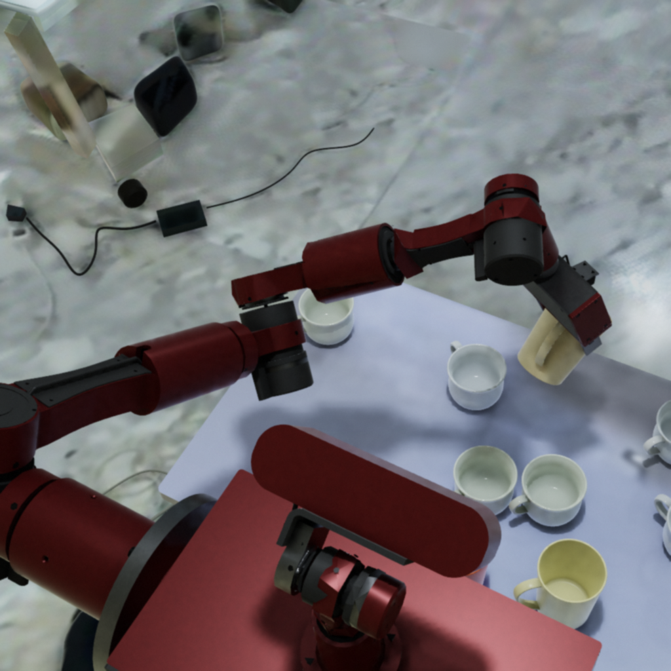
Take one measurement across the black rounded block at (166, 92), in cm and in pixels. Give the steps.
Real size ≈ 16.4 cm
Edge pixels: (151, 72), (184, 117)
Size in pixels = sqrt((184 - 151)^2 + (117 - 72)^2) = 56 px
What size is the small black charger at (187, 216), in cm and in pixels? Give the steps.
Real size ≈ 12.1 cm
Edge pixels: (160, 224), (203, 212)
Size in pixels = sqrt((203 - 160)^2 + (224 - 212)^2) = 45 px
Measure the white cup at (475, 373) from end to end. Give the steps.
Real size ≈ 9.5 cm
Edge pixels: (471, 409), (480, 344)
Size in pixels = sqrt((480 - 471)^2 + (409 - 344)^2) = 66 px
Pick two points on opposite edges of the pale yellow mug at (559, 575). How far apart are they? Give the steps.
Real size ≈ 7.8 cm
Edge pixels: (537, 564), (598, 596)
Size in pixels = sqrt((598 - 537)^2 + (596 - 564)^2) = 69 px
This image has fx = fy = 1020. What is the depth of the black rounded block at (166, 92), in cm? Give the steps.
Depth = focal length * real size / size in pixels = 1020 * 16.4 / 56 = 298.7 cm
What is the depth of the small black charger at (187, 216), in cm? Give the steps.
Depth = focal length * real size / size in pixels = 1020 * 12.1 / 45 = 274.3 cm
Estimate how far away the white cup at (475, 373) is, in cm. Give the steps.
Depth = focal length * real size / size in pixels = 1020 * 9.5 / 66 = 146.8 cm
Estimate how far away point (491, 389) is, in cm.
143.4
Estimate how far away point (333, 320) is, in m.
1.604
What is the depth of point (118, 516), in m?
0.867
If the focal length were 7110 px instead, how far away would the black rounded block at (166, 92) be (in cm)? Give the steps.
Depth = focal length * real size / size in pixels = 7110 * 16.4 / 56 = 2082.2 cm
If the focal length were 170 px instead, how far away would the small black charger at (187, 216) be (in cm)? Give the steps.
Depth = focal length * real size / size in pixels = 170 * 12.1 / 45 = 45.7 cm
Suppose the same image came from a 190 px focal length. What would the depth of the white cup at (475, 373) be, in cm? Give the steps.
Depth = focal length * real size / size in pixels = 190 * 9.5 / 66 = 27.3 cm
